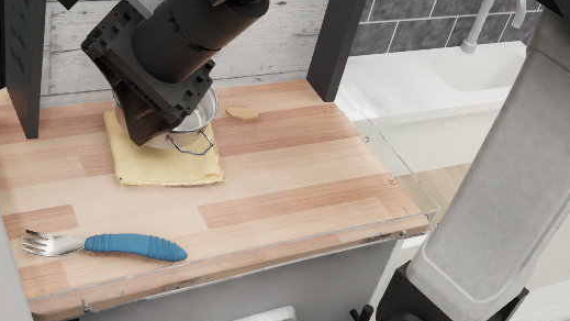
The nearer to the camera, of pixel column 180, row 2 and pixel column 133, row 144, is pixel column 180, row 2.
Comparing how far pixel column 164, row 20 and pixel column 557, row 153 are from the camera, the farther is pixel column 164, row 20.
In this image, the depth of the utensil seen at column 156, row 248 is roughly 64.0 centimeters.
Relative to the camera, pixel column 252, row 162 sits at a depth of 77.8 centimeters.
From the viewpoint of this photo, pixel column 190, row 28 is 56.0 centimeters away.
